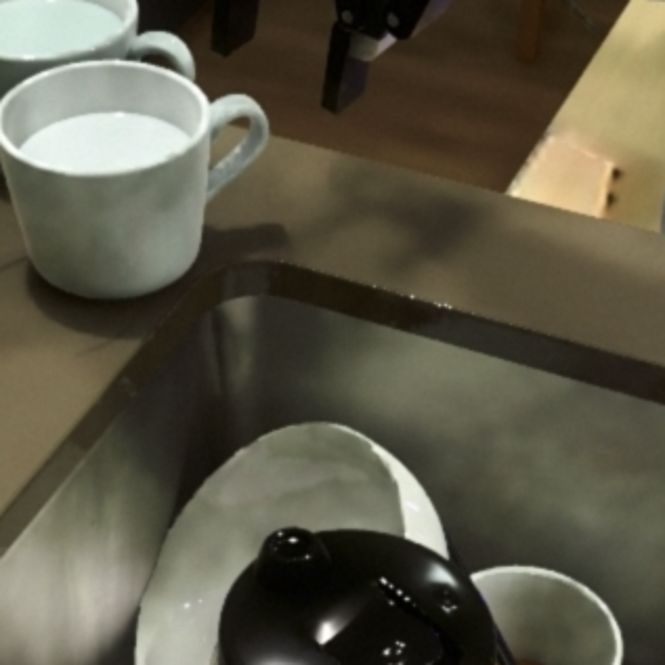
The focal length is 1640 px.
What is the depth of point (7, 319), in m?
0.708
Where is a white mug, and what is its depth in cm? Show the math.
Location: (110, 189)
Endpoints: (75, 293), (151, 65)
Apparent size = sqrt((151 - 75)**2 + (293 - 65)**2) = 240 px
Physical size ~ 10.6 cm
Depth = focal length * physical size / apparent size = 1640 * 10.6 / 240 = 72.4 cm
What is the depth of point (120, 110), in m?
0.732
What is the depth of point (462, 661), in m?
0.556
